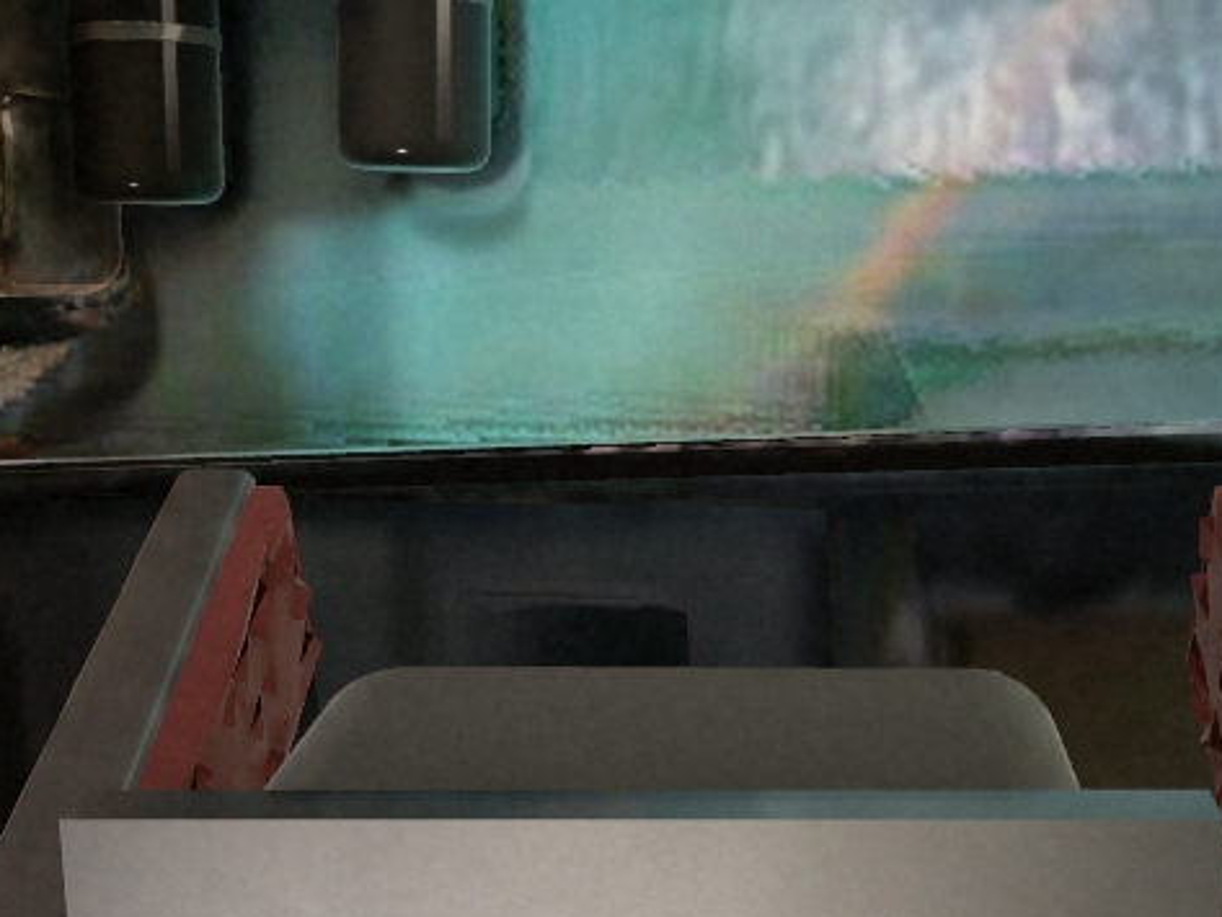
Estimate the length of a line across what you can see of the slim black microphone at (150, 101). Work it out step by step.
Physical size ≈ 2.1 cm
Opposite edges: (70, 103), (222, 100)
Size in pixels = √((222 − 70)² + (103 − 100)²) = 152 px
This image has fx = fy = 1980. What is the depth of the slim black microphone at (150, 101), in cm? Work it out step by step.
Distance from the camera = focal length × physical size ÷ size in pixels = 1980 × 2.1 ÷ 152 = 27.4 cm
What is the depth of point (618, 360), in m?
0.28
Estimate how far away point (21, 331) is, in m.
0.31
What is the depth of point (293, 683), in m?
0.14
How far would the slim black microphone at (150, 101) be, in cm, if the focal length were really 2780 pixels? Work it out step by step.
Distance from the camera = focal length × physical size ÷ size in pixels = 2780 × 2.1 ÷ 152 = 38.4 cm
